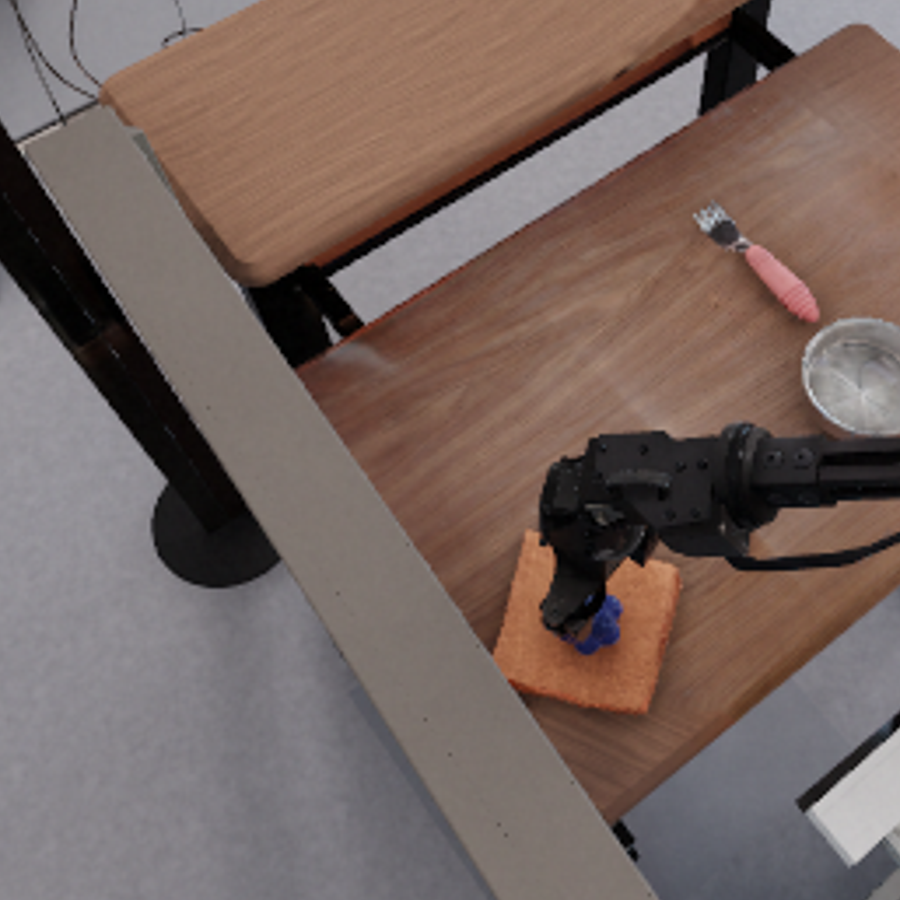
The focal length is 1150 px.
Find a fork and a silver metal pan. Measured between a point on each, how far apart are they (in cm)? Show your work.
Fork: pixel (800, 306), depth ≈ 88.7 cm
Silver metal pan: pixel (859, 369), depth ≈ 87.3 cm
Difference across the image ≈ 6.5 cm
Depth difference = 88.7 − 87.3 = 1.4 cm
Straight-line distance = √(difference across the image² + depth difference²) = √(6.5² + 1.4²) = 6.6 cm
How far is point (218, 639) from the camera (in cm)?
139.5
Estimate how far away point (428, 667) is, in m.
0.537
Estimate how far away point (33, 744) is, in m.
1.330
